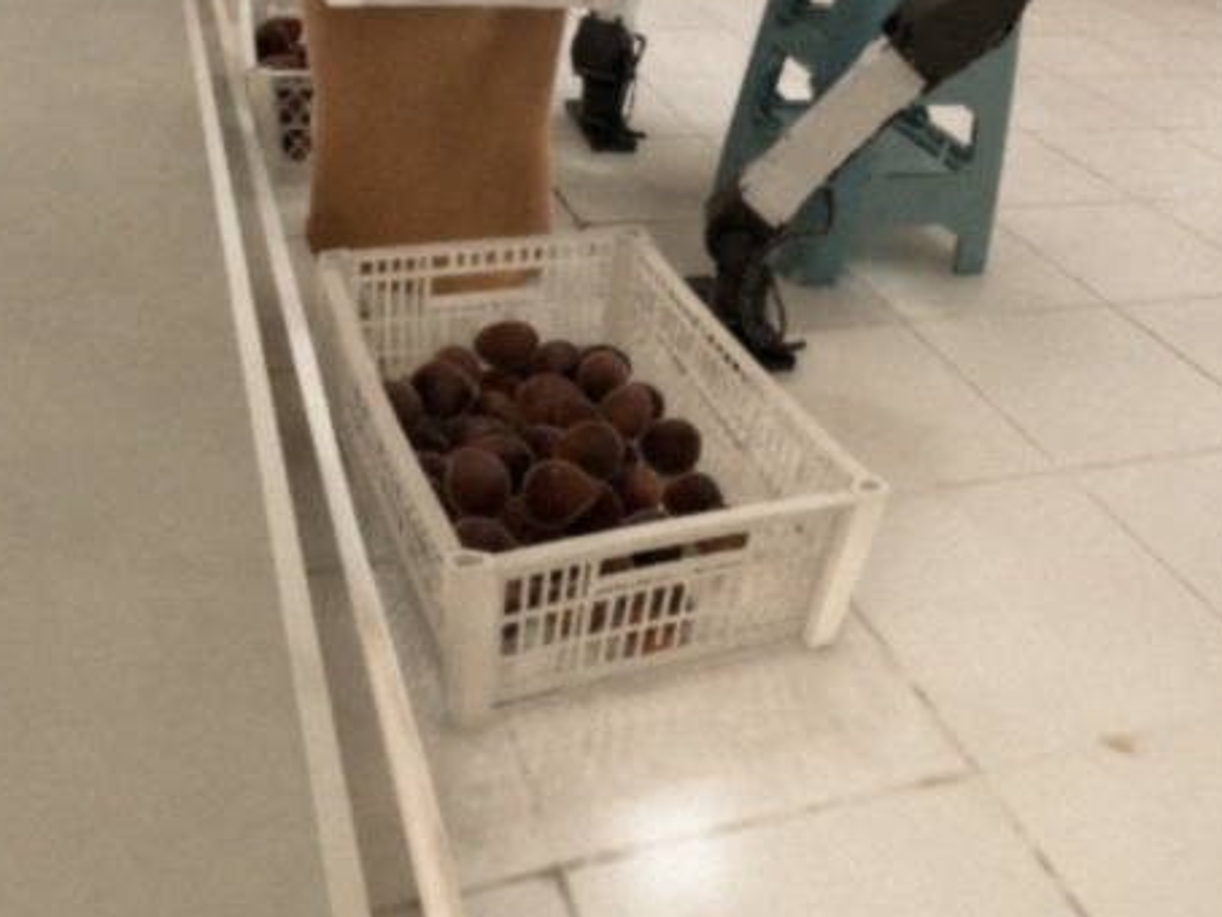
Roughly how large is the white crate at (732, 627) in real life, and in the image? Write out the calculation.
Actual span: about 35.7 cm
Opposite edges: (364, 497), (789, 396)
Span in pixels = sqrt((789 - 364)^2 + (497 - 396)^2) = 437 px
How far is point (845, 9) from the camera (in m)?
1.230
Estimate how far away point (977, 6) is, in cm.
100.0
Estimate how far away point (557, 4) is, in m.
1.044
